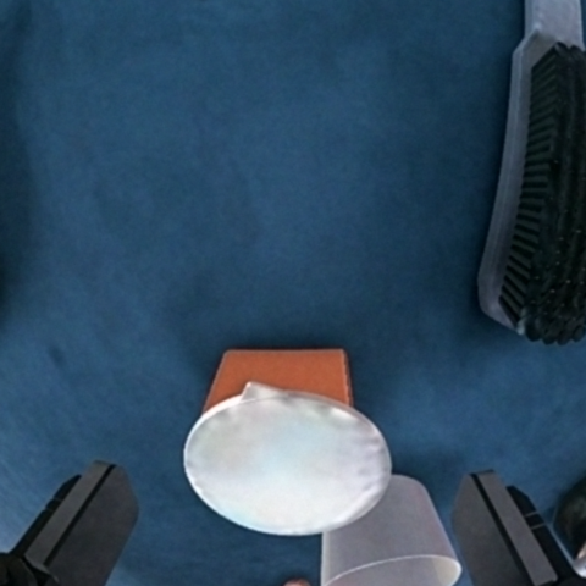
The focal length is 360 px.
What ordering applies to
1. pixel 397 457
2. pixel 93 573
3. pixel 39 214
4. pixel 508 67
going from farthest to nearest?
pixel 397 457
pixel 39 214
pixel 508 67
pixel 93 573

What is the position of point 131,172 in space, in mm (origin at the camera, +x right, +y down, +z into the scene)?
(-56, -39, 108)

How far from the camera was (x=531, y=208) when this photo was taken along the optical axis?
0.283 ft

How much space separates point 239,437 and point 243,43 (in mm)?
116

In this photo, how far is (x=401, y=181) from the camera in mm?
105

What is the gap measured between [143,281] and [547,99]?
0.476 feet

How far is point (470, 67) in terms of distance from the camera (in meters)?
0.092

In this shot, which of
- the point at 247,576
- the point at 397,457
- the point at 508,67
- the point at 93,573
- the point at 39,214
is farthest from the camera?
the point at 247,576

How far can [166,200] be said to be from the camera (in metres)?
0.110

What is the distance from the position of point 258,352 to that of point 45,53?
145 millimetres

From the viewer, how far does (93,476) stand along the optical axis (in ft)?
0.231

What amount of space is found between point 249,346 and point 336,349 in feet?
0.098

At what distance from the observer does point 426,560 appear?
122 millimetres

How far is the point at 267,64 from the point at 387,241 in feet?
0.227

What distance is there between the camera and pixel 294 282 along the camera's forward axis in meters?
0.116

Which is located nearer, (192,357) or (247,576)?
(192,357)

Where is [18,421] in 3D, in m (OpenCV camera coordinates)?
(-0.148, 0.076, 0.147)

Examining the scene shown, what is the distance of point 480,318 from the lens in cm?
11.7

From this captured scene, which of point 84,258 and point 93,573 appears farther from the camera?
point 84,258

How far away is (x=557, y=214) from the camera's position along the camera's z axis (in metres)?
0.080

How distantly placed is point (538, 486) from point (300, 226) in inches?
7.39

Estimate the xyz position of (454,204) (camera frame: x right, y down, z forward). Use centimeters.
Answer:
(5.3, -2.8, 10.6)

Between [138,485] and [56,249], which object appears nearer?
[56,249]
